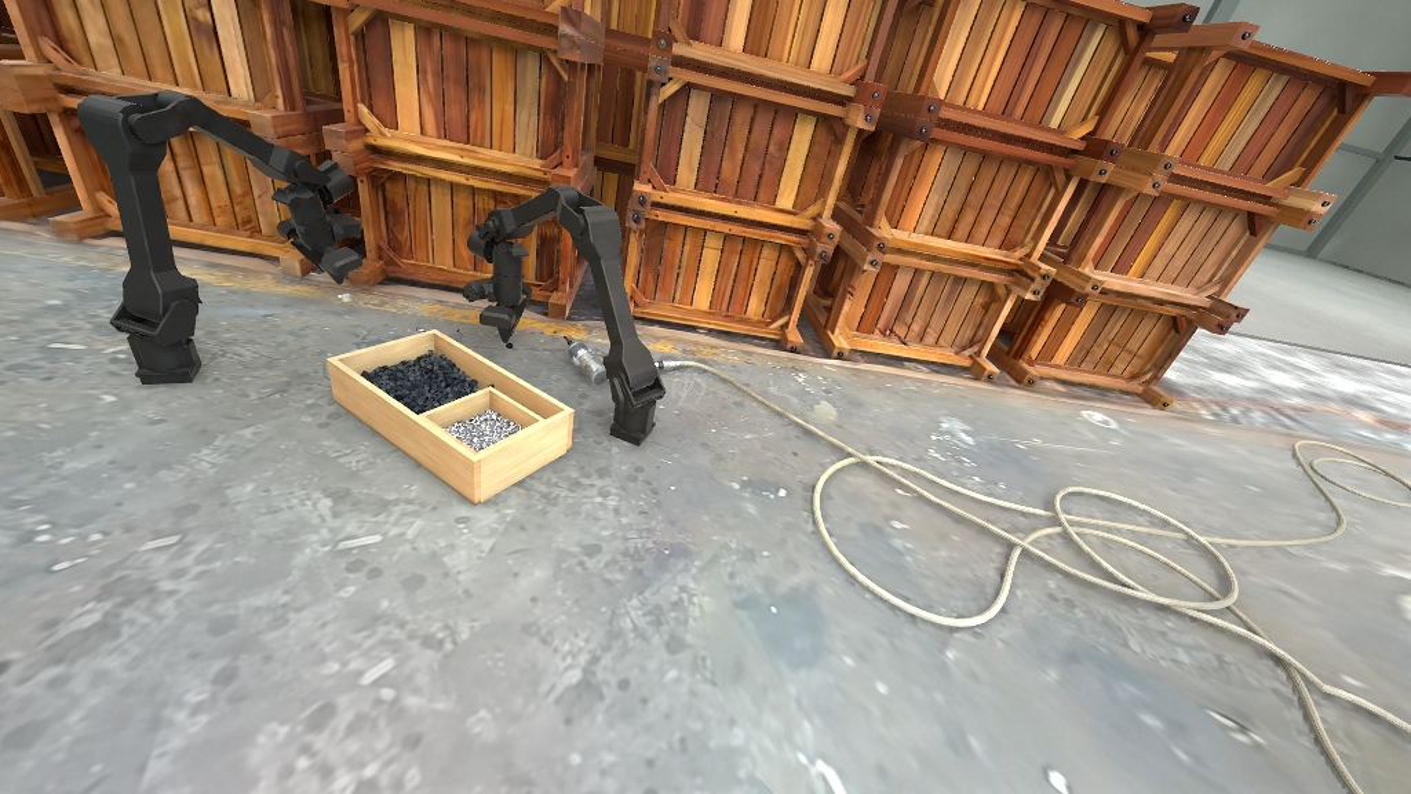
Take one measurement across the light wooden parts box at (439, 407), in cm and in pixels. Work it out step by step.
True size ≈ 38.7 cm
Edges: (346, 353), (540, 467)
Size in pixels = sqrt((540 - 346)^2 + (467 - 353)^2) = 225 px
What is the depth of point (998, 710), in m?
0.674
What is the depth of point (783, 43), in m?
1.180
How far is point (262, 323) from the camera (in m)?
1.081
